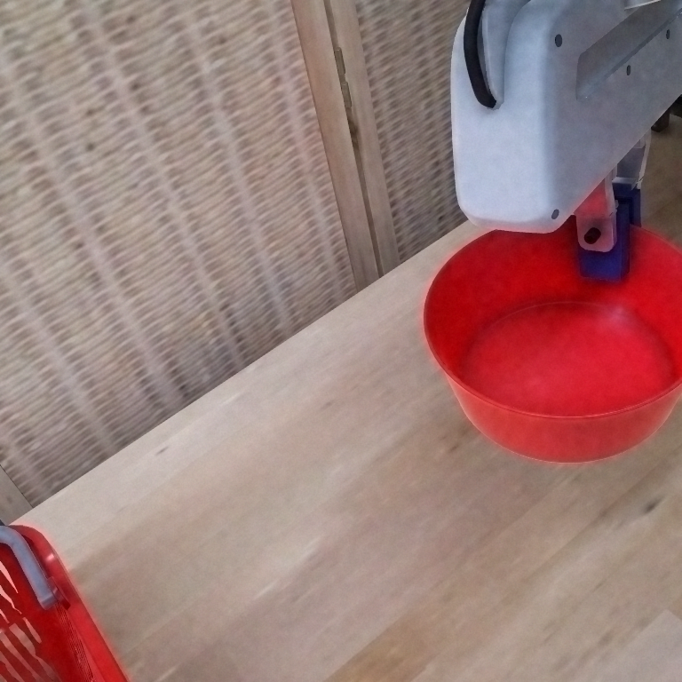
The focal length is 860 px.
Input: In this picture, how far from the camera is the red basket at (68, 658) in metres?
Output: 0.516m
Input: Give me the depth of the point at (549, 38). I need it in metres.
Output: 0.266m
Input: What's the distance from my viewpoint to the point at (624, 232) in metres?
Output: 0.375m
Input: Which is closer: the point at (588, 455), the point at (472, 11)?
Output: The point at (472, 11)
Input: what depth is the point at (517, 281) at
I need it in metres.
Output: 0.413m
